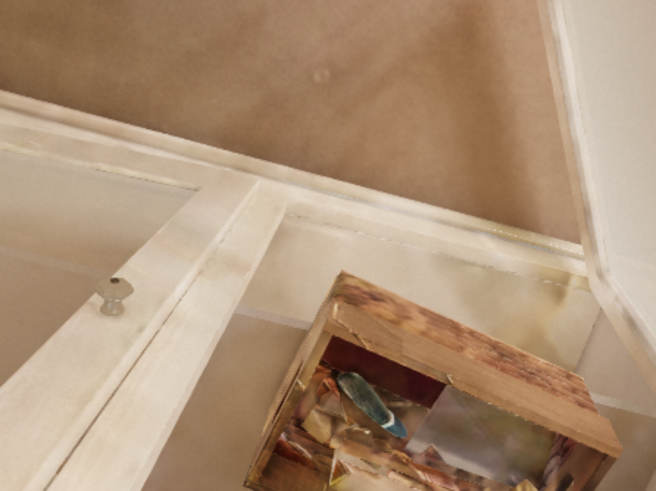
1. How far back from the lens is the spot at pixel (546, 356)?
1: 1.67 m 2: 4.18 m 3: 2.64 m 4: 1.05 m
4
2. How much greater is the camera distance to the spot at pixel (215, 477) than to the open container at (487, 452)?
1: 0.13 m 2: 0.08 m
1
3. Work out how far the open container at (487, 452) is from the spot at pixel (609, 294).
1: 0.08 m 2: 0.30 m 3: 0.15 m 4: 0.04 m
2
4. Which object, the spot at pixel (556, 69) or the spot at pixel (303, 140), has more distance to the camera?
1: the spot at pixel (556, 69) 2: the spot at pixel (303, 140)
2
5. Of the spot at pixel (228, 43) and the spot at pixel (609, 294), which one is farther from the camera?
1: the spot at pixel (609, 294) 2: the spot at pixel (228, 43)
2
6. Please report the distance between the lens and the spot at pixel (569, 432).
1: 0.60 m 2: 1.16 m 3: 2.22 m
1
7. How far from the spot at pixel (228, 43) is the spot at pixel (556, 69)?
1: 0.12 m 2: 0.06 m 3: 0.47 m 4: 0.24 m
3
